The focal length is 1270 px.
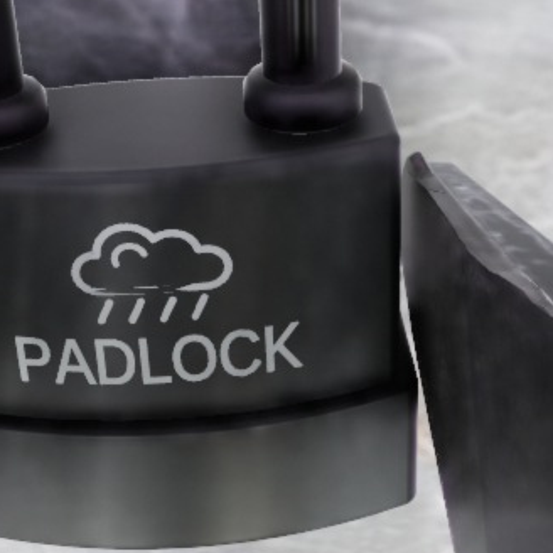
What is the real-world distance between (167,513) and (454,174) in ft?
0.162

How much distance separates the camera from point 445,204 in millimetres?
128

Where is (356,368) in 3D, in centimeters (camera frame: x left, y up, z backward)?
(-0.9, -1.0, -14.1)

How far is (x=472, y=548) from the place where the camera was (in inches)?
5.02

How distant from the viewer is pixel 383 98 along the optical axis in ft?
0.452

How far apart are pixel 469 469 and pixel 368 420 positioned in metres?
0.020

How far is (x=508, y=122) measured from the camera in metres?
0.169

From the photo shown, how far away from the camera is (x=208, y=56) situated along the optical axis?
0.160 metres

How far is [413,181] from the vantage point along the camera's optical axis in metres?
0.140

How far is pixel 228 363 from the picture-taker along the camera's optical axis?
0.448 ft

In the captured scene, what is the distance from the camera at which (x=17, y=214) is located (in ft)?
0.417

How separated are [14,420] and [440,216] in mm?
52

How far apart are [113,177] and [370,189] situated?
2.6cm

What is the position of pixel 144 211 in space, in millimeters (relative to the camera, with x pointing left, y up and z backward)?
(13, 6, -126)
